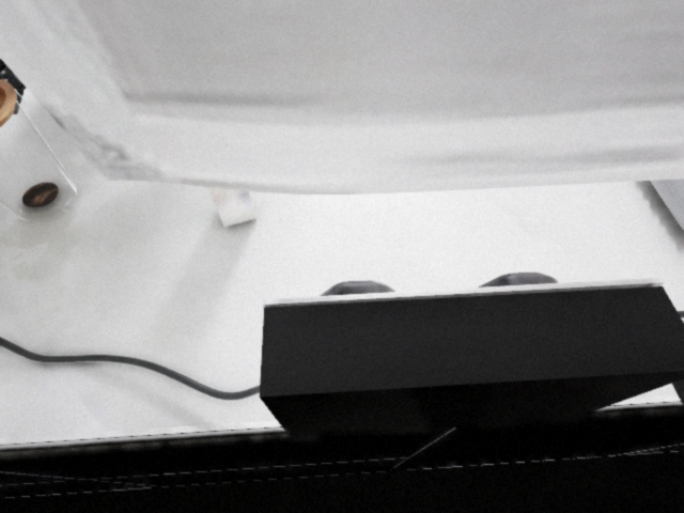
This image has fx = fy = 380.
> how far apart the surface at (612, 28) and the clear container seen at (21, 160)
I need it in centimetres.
approximately 51.3 cm
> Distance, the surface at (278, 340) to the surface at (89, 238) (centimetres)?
approximately 43.1 cm
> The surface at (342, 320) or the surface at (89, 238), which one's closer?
the surface at (342, 320)
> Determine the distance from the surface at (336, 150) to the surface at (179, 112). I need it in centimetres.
approximately 3.1 cm
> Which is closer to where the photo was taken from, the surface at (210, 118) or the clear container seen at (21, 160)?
the surface at (210, 118)
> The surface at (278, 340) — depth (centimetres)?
approximately 12.7 cm
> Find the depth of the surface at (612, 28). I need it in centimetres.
approximately 6.1 cm
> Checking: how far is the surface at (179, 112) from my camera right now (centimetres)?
approximately 7.3 cm
